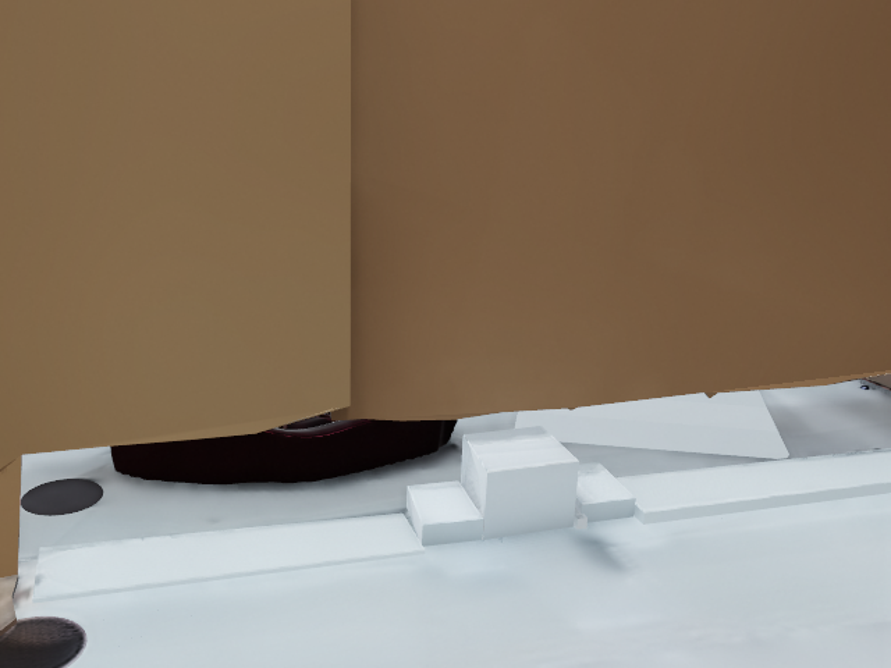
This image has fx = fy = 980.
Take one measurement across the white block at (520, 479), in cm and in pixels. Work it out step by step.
Actual size ≈ 6.7 cm
Edge pixels: (514, 428), (527, 532)
Apparent size = √((527 - 514)² + (532 - 428)²) = 105 px
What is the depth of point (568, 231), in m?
0.56
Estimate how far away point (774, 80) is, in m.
0.57
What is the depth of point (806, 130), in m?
0.59
